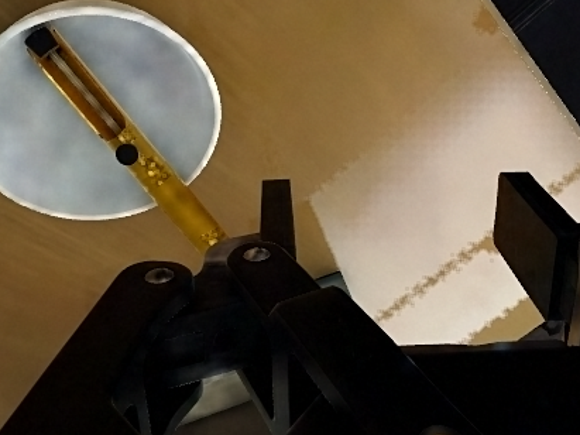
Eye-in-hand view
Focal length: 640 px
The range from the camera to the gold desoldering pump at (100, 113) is 34 centimetres.
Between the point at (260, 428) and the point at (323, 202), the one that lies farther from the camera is the point at (260, 428).
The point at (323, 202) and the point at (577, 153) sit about 22 centimetres from each other.
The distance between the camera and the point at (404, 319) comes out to 63 centimetres.
